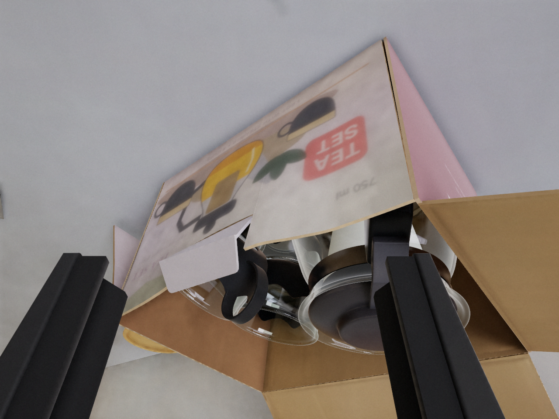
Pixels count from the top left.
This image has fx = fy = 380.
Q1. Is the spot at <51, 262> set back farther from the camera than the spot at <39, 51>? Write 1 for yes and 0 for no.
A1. 1

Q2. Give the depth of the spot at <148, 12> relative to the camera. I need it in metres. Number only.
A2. 0.219

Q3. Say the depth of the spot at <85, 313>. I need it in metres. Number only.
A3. 0.095

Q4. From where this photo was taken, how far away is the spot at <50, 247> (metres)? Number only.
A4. 0.416

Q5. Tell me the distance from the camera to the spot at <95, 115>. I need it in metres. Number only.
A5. 0.277

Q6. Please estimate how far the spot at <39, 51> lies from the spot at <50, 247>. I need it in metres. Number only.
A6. 0.244

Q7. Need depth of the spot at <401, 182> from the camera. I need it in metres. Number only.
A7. 0.143

